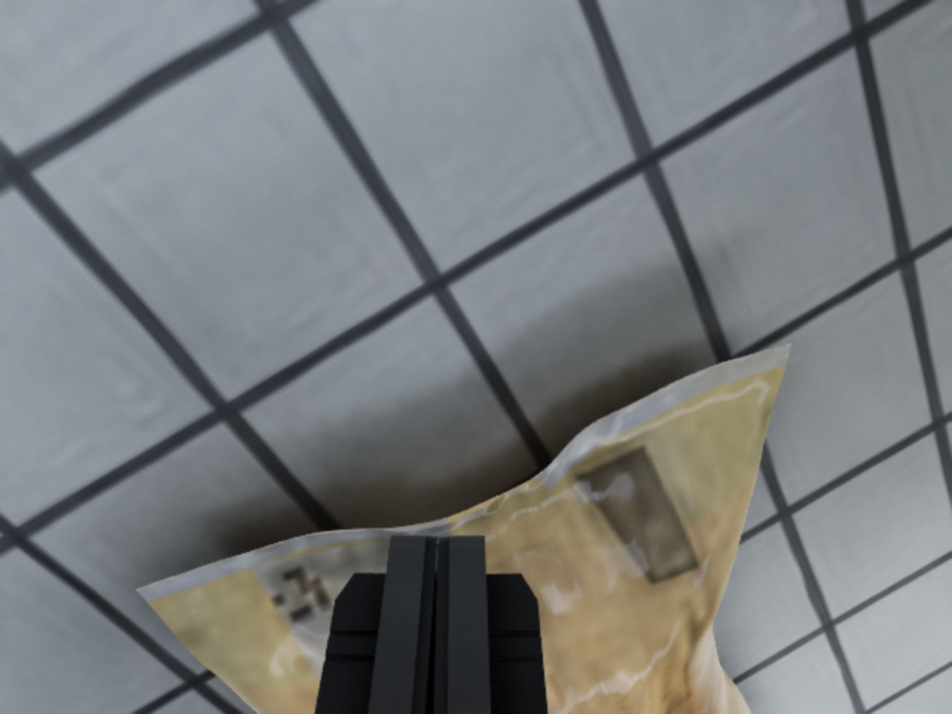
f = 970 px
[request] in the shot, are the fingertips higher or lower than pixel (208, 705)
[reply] Higher
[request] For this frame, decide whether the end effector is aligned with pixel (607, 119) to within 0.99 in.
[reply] No
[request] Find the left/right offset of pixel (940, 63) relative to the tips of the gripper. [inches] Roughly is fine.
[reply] right by 3
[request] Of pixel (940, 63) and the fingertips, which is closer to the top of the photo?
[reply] Pixel (940, 63)
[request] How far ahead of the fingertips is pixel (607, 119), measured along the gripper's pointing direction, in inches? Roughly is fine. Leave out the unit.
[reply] 2
